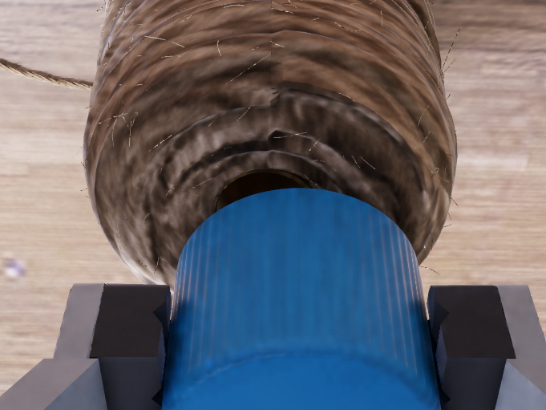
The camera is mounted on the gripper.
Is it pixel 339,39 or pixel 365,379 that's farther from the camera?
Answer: Looking at pixel 339,39 and pixel 365,379, the one further back is pixel 339,39.
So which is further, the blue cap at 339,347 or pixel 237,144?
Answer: Depth comparison of the blue cap at 339,347 and pixel 237,144: the farther is pixel 237,144.
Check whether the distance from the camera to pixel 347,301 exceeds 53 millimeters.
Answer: yes
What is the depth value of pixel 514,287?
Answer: In this image, the depth of pixel 514,287 is roughly 139 millimeters.
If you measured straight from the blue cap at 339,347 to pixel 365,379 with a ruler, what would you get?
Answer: distance from the blue cap at 339,347 to pixel 365,379 is roughly 7 millimeters
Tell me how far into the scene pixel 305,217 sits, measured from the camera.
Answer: The estimated depth of pixel 305,217 from the camera is 141 millimeters.
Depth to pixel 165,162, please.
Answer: The depth of pixel 165,162 is 153 millimeters.
